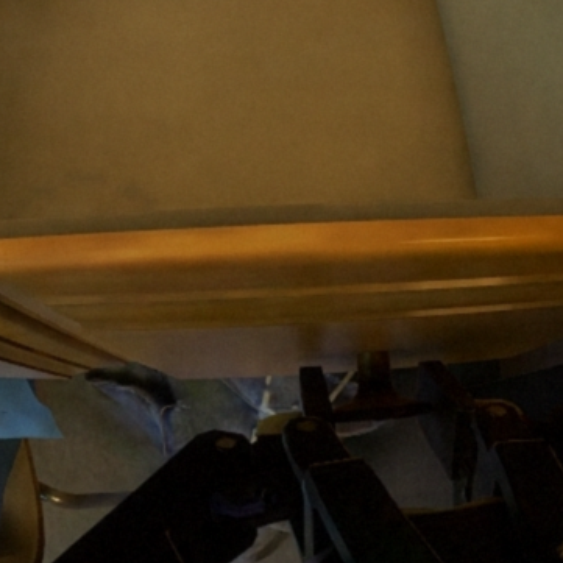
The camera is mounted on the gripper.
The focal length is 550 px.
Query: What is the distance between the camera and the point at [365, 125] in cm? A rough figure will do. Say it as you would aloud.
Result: twenty-four centimetres
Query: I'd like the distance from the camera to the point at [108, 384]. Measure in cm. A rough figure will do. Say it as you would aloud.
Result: seventy-four centimetres
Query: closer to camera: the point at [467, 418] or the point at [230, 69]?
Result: the point at [467, 418]
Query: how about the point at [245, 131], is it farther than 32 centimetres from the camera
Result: nope
